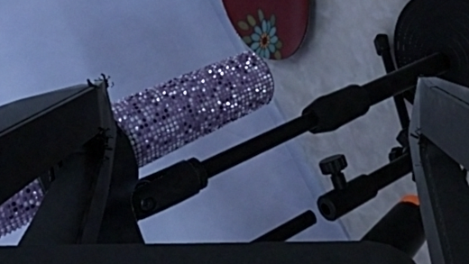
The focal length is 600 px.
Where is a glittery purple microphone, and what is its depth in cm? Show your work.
Pixel: (152, 120)
Edge pixels: (182, 74), (210, 132)
Apparent span = sqrt((210 - 182)^2 + (132 - 74)^2) = 64 px
Actual span ≈ 3.5 cm
Distance from the camera = focal length * actual span / apparent span = 600 * 3.5 / 64 = 32.8 cm
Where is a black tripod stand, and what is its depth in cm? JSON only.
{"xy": [358, 190], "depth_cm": 40.2}
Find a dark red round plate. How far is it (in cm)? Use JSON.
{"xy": [277, 26], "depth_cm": 64.7}
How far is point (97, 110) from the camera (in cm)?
11.3
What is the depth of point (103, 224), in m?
0.30
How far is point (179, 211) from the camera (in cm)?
64.3
